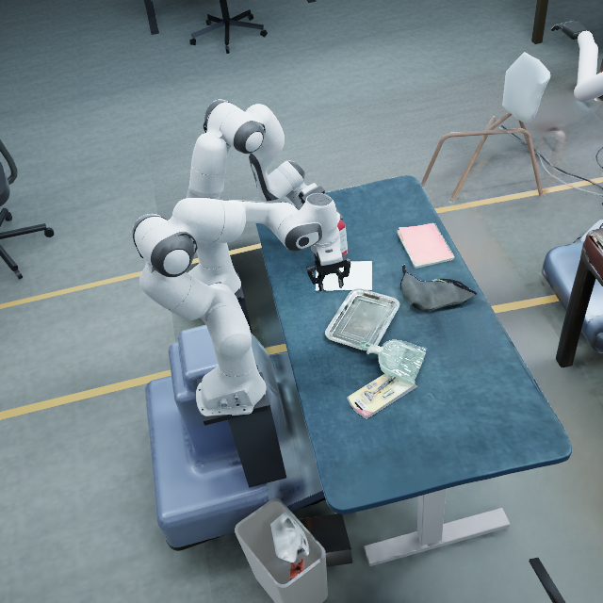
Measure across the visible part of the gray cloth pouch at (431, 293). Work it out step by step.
Real size ≈ 23.0 cm
Edge pixels: (400, 284), (464, 303)
Size in the image = √((464 − 400)² + (303 − 284)²) = 67 px
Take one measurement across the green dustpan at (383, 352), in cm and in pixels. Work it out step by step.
Real size ≈ 20.4 cm
Edge pixels: (360, 345), (421, 366)
Size in the image = √((421 − 360)² + (366 − 345)²) = 65 px
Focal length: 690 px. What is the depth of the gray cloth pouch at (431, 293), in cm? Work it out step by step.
Distance from the camera = focal length × real size / size in the image = 690 × 23.0 / 67 = 236.9 cm
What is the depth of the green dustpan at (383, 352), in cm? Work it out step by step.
Distance from the camera = focal length × real size / size in the image = 690 × 20.4 / 65 = 216.6 cm
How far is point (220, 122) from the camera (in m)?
2.128
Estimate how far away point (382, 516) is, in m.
2.687
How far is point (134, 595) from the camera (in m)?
2.571
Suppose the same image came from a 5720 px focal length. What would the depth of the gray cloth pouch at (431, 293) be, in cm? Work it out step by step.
Distance from the camera = focal length × real size / size in the image = 5720 × 23.0 / 67 = 1963.6 cm
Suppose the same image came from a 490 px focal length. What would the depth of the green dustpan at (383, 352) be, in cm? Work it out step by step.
Distance from the camera = focal length × real size / size in the image = 490 × 20.4 / 65 = 153.8 cm
